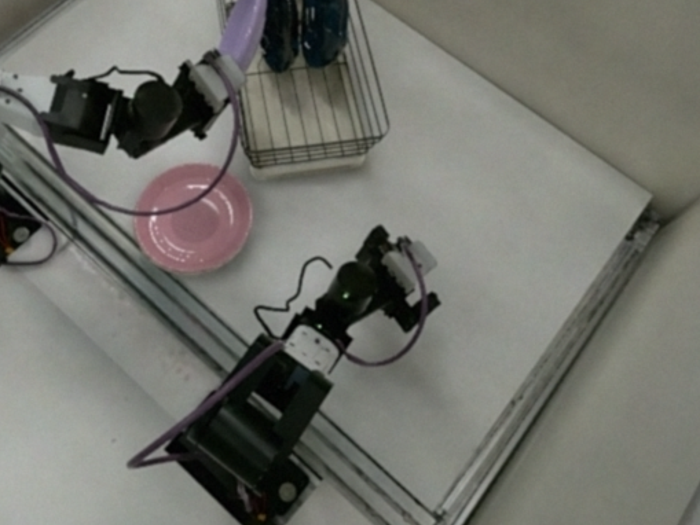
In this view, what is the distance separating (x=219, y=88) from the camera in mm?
736

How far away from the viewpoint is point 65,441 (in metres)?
0.956

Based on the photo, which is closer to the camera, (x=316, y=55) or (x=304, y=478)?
(x=304, y=478)

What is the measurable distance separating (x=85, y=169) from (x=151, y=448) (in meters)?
0.702

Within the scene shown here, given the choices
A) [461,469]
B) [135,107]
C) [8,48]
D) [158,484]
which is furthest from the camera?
[8,48]

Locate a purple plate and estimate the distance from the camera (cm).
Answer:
[241, 39], 96.7 cm

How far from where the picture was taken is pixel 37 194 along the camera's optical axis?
1087mm

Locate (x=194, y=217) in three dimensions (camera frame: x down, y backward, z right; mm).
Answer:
(-80, -1070, -272)

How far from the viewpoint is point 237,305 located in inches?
41.77

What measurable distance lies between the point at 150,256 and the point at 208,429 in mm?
479

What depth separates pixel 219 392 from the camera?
55.9cm

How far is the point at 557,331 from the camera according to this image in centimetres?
112.7

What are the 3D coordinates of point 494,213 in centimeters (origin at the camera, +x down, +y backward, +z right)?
(-9.4, -117.8, 25.4)

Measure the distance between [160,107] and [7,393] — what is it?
0.564m

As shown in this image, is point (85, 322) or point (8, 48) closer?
point (85, 322)

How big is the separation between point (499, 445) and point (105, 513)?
2.060ft

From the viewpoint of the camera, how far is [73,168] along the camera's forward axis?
3.578 feet

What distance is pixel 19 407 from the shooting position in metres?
0.959
